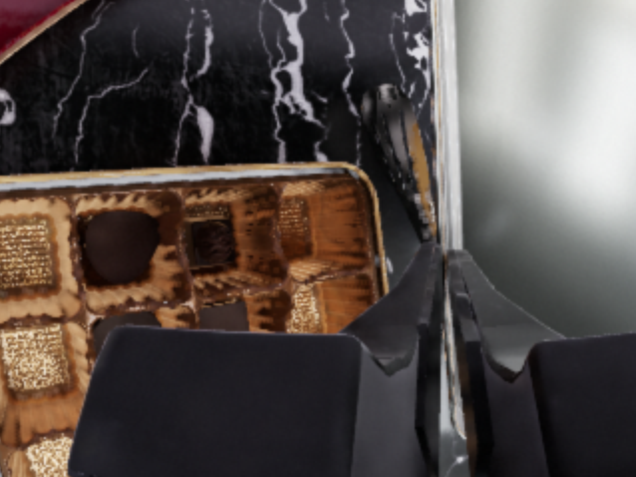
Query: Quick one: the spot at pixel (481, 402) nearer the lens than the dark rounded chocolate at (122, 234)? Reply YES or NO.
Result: YES.
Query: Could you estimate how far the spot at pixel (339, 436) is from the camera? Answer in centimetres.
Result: 3 cm, roughly.
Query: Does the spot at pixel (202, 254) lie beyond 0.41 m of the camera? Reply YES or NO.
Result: NO.
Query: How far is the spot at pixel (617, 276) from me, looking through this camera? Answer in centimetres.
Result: Approximately 15 cm.
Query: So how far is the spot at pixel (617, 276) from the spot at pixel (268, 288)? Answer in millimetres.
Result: About 135 mm, straight-line.
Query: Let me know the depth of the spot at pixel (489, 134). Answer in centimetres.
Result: Somewhere near 13 cm.
